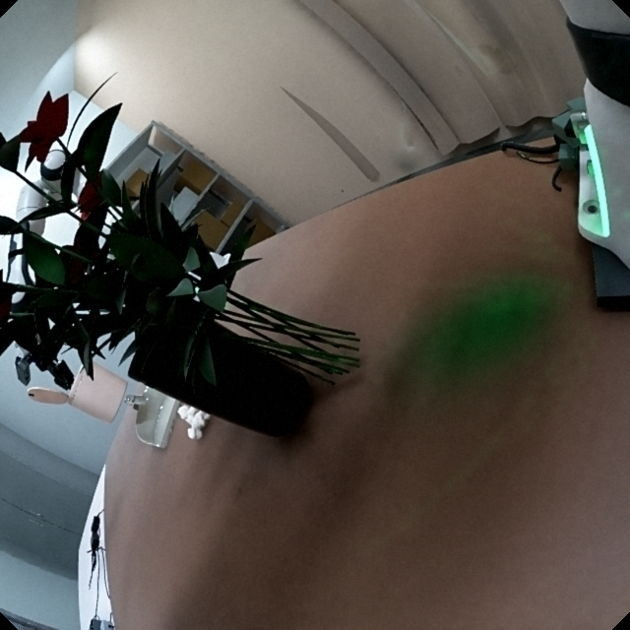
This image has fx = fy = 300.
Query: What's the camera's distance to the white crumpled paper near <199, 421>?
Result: 45.9 centimetres
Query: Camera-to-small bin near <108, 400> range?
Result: 57.5 centimetres
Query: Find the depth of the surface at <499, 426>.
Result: 15.9 centimetres
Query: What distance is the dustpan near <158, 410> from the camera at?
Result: 72.3 centimetres
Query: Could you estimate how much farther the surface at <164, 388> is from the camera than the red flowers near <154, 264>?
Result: 6.9 centimetres
